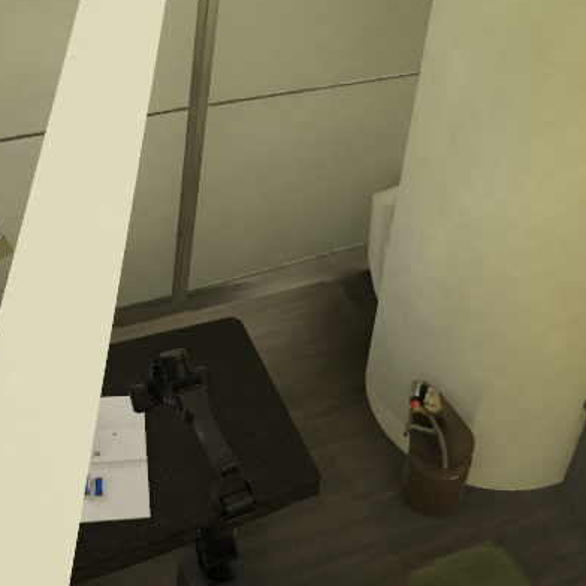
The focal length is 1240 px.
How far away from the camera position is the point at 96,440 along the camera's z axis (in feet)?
10.353

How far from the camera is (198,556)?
9.353 feet

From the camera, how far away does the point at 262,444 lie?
320.9 cm

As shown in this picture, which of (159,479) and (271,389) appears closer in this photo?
(159,479)

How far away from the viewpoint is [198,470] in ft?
10.293

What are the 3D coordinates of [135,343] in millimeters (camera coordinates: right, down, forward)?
(-431, 137, 3424)

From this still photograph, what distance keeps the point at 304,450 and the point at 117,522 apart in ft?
1.671

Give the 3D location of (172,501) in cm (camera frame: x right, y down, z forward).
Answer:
(-29.3, 51.0, 306.5)

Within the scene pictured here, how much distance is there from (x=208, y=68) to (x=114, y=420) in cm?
116.0

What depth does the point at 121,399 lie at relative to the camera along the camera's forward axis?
327.2 cm

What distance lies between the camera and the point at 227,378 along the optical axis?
3.358 meters

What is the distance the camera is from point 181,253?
4.382 m

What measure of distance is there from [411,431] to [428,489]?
0.628 feet

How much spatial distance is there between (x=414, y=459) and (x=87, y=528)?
4.152 ft

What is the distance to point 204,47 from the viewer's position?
3.683 metres

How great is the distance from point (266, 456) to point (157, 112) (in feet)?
3.975

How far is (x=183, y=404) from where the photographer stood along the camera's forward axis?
105.93 inches

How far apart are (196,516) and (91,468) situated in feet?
0.963

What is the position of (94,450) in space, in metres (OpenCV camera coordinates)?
(-0.493, 0.393, 3.132)
